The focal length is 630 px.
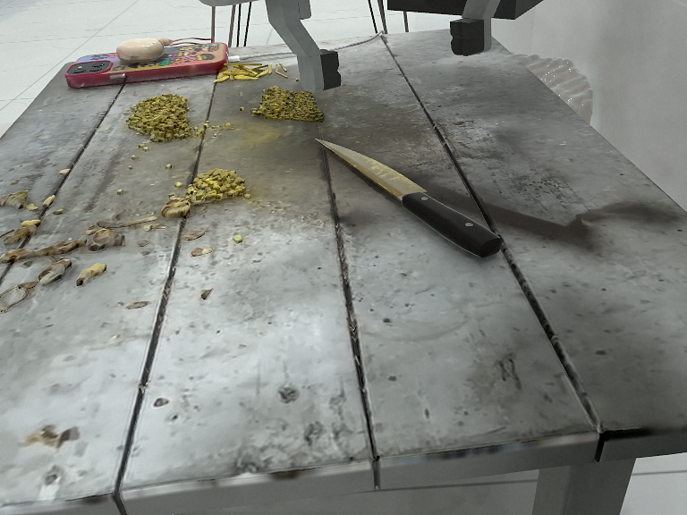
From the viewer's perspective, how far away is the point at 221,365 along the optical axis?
27.6 cm

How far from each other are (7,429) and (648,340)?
26.9 centimetres

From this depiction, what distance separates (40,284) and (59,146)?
201 mm

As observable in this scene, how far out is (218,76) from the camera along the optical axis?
0.61 m

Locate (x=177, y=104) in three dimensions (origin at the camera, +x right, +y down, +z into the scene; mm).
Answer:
(-141, -130, 535)

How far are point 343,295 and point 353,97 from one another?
0.28 metres

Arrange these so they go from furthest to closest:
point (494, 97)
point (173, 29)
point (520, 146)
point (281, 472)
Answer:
1. point (173, 29)
2. point (494, 97)
3. point (520, 146)
4. point (281, 472)

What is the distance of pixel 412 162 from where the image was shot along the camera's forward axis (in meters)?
0.43

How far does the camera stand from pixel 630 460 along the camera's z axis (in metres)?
0.34

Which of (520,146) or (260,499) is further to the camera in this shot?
(520,146)

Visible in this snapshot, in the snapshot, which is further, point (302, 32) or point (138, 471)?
point (302, 32)

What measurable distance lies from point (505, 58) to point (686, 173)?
0.29 meters

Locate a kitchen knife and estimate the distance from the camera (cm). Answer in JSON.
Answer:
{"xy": [401, 187], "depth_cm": 39.2}

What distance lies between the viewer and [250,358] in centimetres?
27.9

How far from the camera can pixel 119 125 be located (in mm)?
528

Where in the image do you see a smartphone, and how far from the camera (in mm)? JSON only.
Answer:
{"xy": [173, 61], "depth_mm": 633}

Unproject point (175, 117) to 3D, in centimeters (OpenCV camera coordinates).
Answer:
(-13.4, -11.2, 50.5)

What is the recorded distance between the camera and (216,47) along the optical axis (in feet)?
2.18

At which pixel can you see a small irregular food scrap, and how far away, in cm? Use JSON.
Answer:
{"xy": [60, 269], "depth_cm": 34.1}

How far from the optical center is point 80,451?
0.24 m
